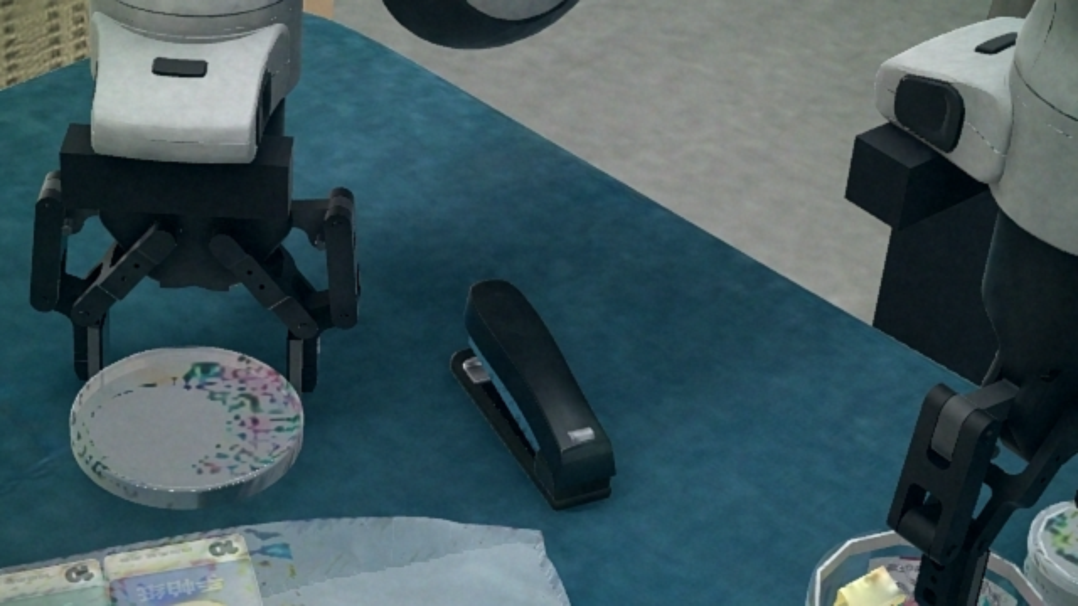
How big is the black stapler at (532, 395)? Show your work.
Physical span ≈ 11.5 cm
Edges: (466, 303), (606, 498)
Apparent span = √((606 − 466)² + (498 − 303)²) = 240 px
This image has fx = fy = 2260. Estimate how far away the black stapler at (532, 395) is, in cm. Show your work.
Distance = focal length × physical span ÷ apparent span = 2260 × 11.5 ÷ 240 = 108.3 cm
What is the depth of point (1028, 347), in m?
0.747
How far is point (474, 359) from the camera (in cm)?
108.4
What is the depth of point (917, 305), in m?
1.330
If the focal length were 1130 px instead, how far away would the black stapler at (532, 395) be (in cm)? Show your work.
Distance = focal length × physical span ÷ apparent span = 1130 × 11.5 ÷ 240 = 54.1 cm
